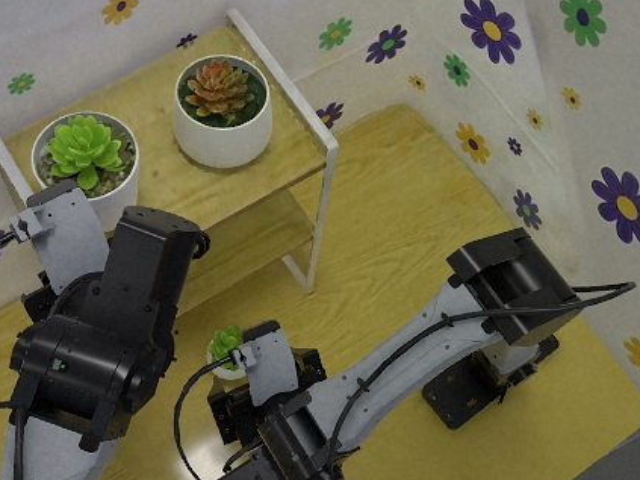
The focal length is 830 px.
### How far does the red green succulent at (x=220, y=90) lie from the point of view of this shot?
Approx. 0.784m

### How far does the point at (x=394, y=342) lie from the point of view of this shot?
Approx. 0.714m

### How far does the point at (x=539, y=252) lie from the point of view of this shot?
Approx. 0.748m

